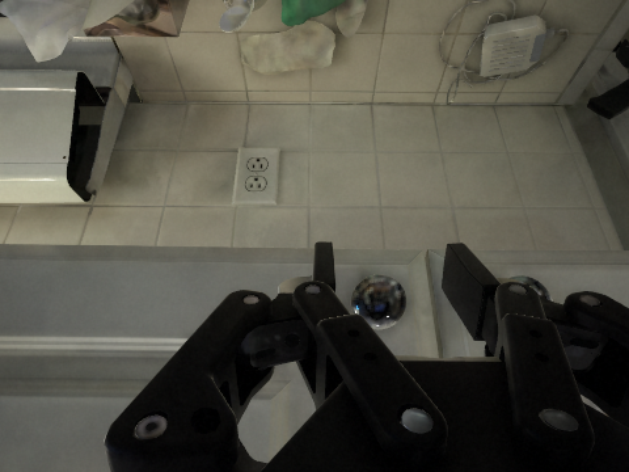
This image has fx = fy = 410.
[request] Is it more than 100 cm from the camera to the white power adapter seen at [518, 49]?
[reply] no
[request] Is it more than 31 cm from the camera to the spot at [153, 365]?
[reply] no
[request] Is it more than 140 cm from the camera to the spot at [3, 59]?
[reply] no
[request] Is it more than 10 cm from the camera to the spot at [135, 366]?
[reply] yes
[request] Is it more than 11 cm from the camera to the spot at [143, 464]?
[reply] no
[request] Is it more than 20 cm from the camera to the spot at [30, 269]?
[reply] yes
